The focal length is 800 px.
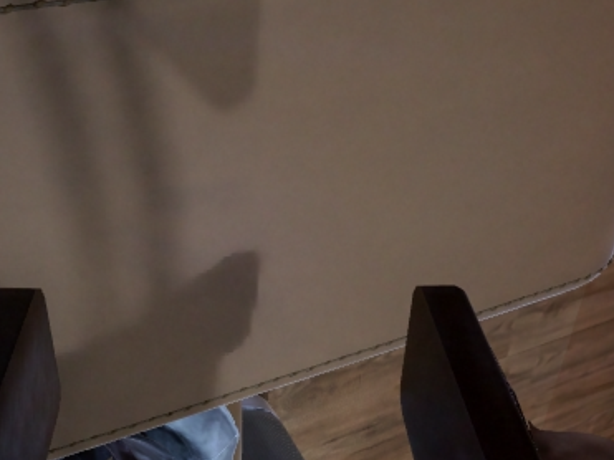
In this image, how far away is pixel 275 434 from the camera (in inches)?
46.46

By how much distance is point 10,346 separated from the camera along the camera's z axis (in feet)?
0.30

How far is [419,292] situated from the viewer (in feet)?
0.36

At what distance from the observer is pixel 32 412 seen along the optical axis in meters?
0.10

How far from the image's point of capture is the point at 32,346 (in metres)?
0.10

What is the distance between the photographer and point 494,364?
94 mm

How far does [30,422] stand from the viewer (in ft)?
0.32

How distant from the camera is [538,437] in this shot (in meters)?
0.09

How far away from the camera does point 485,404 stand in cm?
8.8
